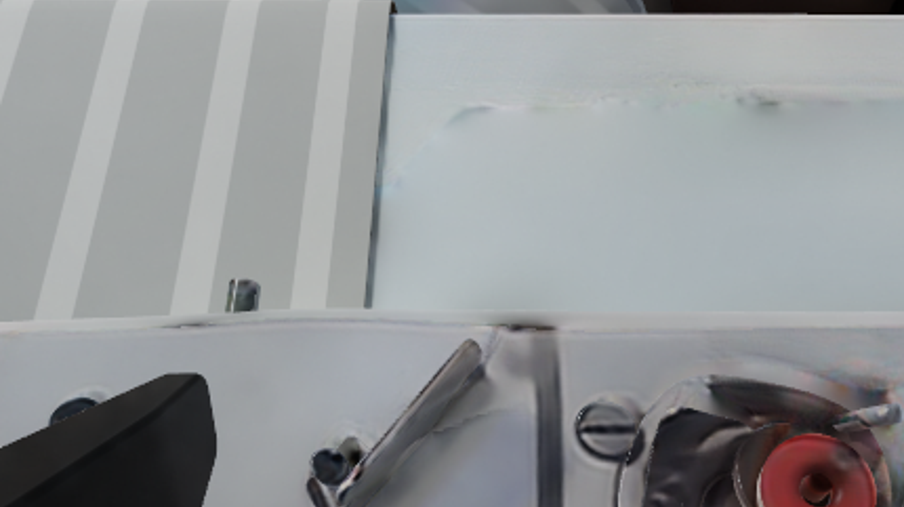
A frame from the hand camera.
Input: Does the red thread spool seen at (860, 487) lie on the left-hand or right-hand side of the gripper?
Output: Right
Input: Check the distance from my fingertips to pixel (688, 451). I need it in cm.
Output: Approximately 7.6 cm
Input: Is the red thread spool seen at (860, 487) still farther away than 8 cm along the line the tool tip is pointing?
Output: No
Input: Using the camera on my hand, how far up or down is the red thread spool seen at (860, 487) from where I point, in cm?
Output: 4.1 cm down
